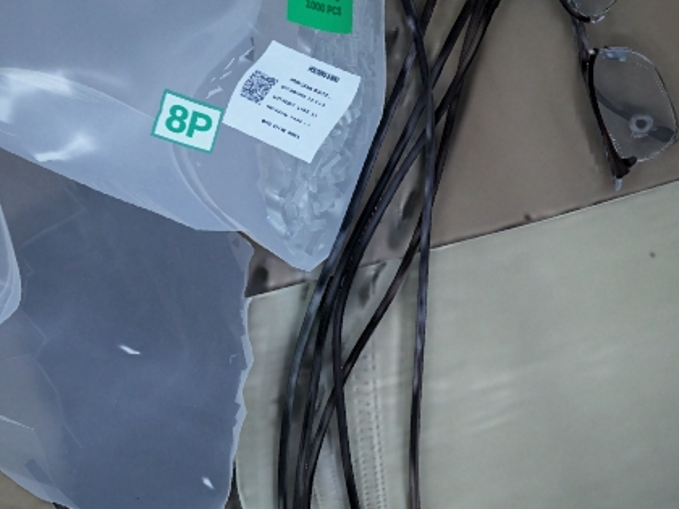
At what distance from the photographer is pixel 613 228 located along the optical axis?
1895 mm

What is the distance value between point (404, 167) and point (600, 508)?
201mm

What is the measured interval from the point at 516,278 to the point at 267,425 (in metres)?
0.148

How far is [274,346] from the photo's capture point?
1.891 metres

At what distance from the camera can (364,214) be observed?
74.05 inches

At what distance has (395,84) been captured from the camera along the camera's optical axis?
1.885m

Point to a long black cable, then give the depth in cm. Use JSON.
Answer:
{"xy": [285, 432], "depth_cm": 187.7}

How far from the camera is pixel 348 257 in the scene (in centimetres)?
188.0

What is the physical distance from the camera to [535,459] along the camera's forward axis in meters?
1.885

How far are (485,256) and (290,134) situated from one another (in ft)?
0.418

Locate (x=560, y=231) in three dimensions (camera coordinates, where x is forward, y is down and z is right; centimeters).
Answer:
(189.5, -1.2, 11.3)

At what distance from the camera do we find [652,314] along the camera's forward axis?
1.891 meters

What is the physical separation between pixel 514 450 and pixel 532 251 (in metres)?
0.102

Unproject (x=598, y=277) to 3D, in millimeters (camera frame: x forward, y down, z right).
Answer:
(1893, 12, 133)

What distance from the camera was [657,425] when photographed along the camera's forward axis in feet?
6.188
